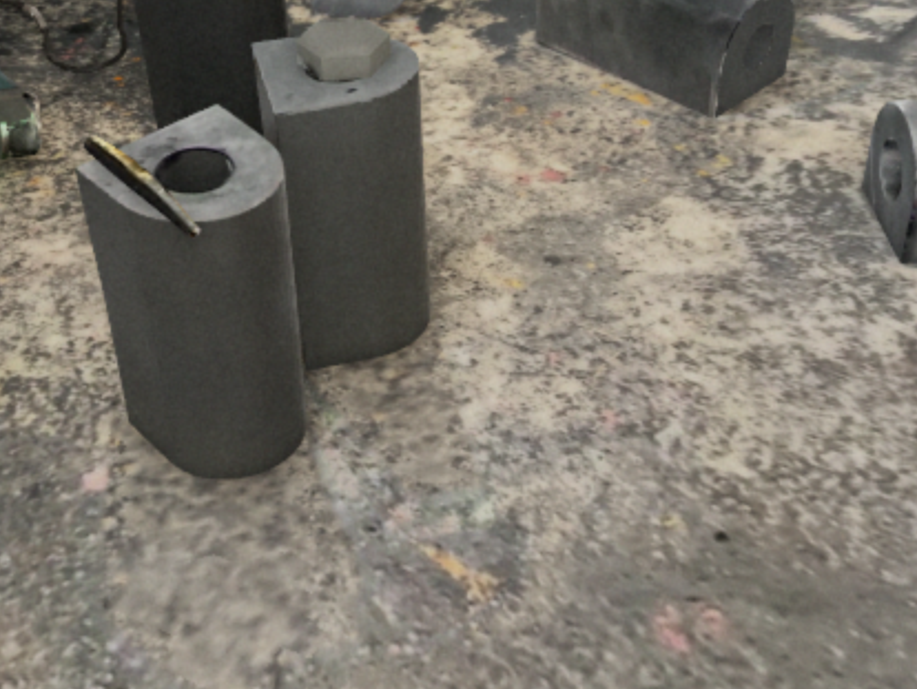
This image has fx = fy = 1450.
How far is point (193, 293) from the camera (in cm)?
116.5
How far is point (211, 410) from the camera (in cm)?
125.4
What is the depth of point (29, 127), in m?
1.687
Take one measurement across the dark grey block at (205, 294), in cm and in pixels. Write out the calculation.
Real size ~ 32.0 cm
Opposite edges: (169, 124), (245, 477)
Size in the image = sqrt((245 - 169)**2 + (477 - 124)**2) = 361 px
